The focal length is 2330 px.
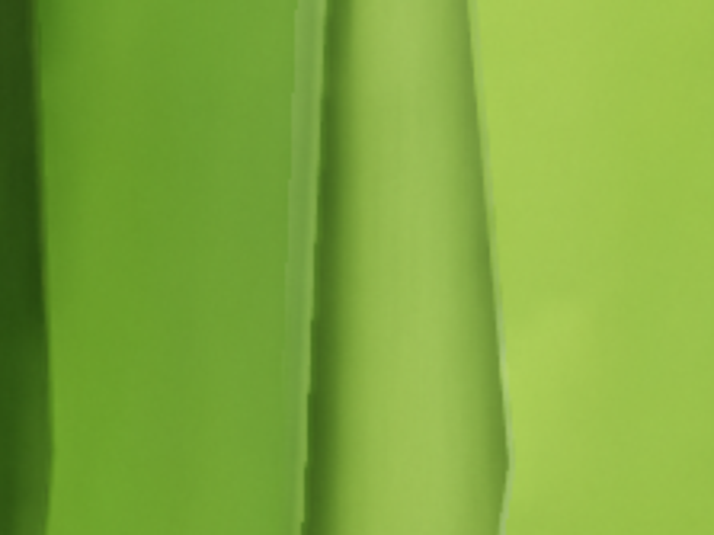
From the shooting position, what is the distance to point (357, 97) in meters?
0.058

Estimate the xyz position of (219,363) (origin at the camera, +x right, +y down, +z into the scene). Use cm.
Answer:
(-0.3, 0.2, 5.8)

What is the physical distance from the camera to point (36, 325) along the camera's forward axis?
6.3 cm

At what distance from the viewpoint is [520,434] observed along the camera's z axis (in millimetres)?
49

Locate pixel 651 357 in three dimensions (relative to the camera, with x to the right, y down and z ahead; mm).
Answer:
(6, 2, 47)

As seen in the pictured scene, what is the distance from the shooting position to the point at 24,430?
2.48 inches

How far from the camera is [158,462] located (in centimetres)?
5.9

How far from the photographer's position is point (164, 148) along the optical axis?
58mm

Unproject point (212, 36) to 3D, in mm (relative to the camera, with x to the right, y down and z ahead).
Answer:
(-4, -6, 57)

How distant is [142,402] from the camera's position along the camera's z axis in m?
0.059

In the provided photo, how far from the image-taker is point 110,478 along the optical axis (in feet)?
0.195

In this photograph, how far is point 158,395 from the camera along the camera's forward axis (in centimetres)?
5.9
